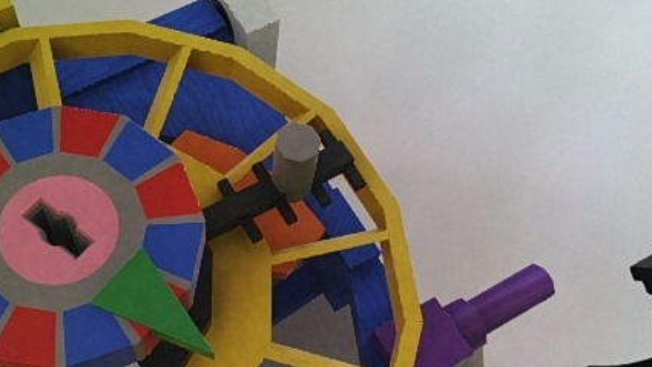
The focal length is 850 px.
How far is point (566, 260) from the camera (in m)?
0.55
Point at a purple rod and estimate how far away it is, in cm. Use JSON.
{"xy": [500, 309], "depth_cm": 35.6}
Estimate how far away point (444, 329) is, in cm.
34.5
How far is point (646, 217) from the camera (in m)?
0.56
